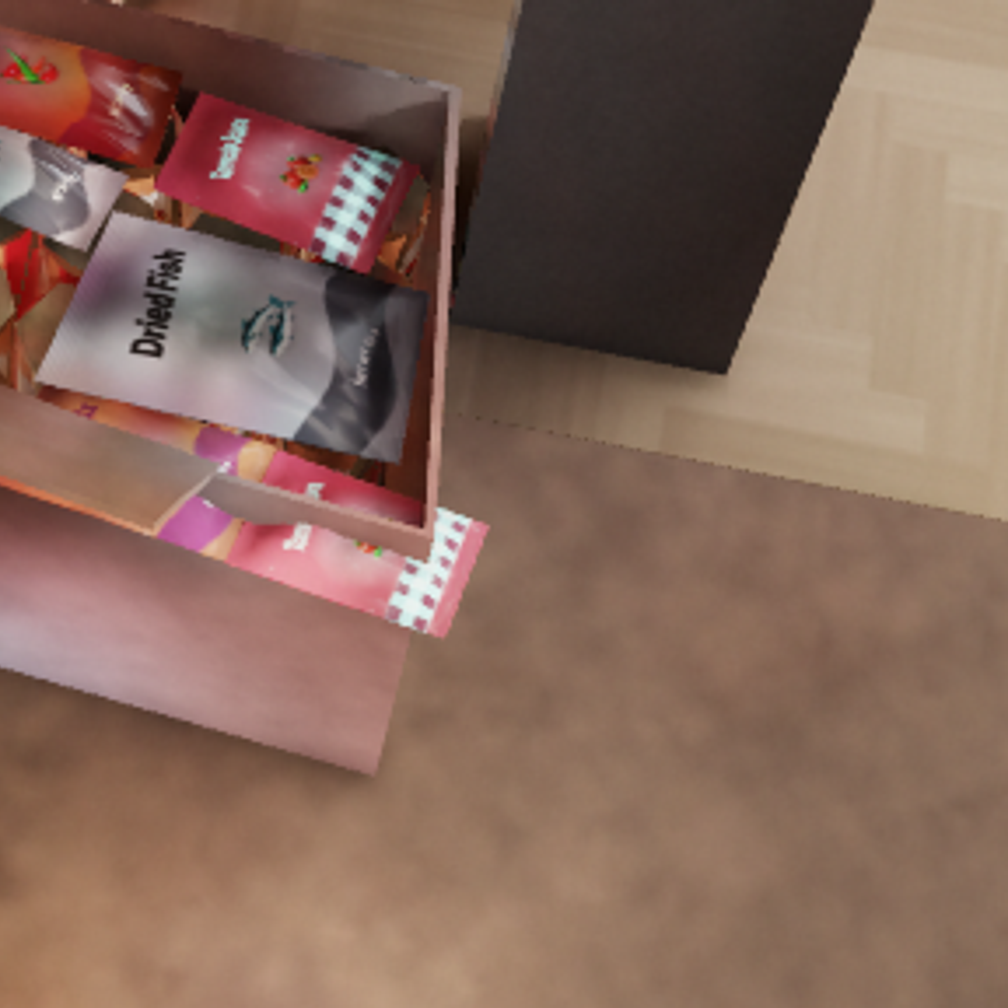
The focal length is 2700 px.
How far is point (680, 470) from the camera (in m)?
1.32
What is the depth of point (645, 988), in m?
1.19
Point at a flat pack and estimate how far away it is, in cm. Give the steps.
Pixel: (330, 362)
Edges: (73, 296), (412, 380)
Size in pixels = sqrt((412 - 73)**2 + (380 - 296)**2) = 349 px
Real size ~ 14.5 cm
Depth = focal length * real size / size in pixels = 2700 * 14.5 / 349 = 112.2 cm
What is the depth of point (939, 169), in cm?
140.8
